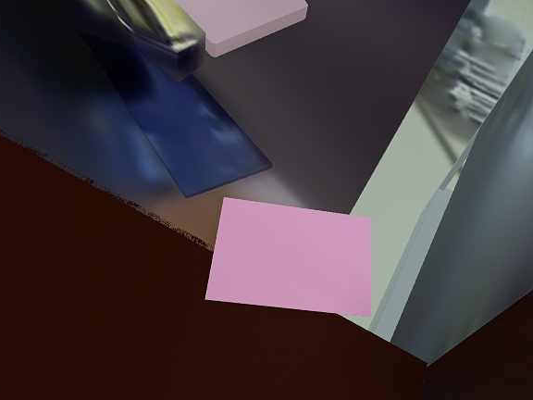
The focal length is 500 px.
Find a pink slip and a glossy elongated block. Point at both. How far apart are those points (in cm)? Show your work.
Pink slip: pixel (313, 266), depth ≈ 44.7 cm
Glossy elongated block: pixel (177, 38), depth ≈ 50.1 cm
Difference in the image plane ≈ 25.9 cm
Depth difference = 50.1 - 44.7 = 5.4 cm
Total distance = √(difference in the image plane² + depth difference²) = √(25.9² + 5.4²) = 26.5 cm
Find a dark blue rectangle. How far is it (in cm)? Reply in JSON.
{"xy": [184, 111], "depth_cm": 50.2}
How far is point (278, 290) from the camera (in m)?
0.43
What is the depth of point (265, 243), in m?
0.45
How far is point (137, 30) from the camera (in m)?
0.52
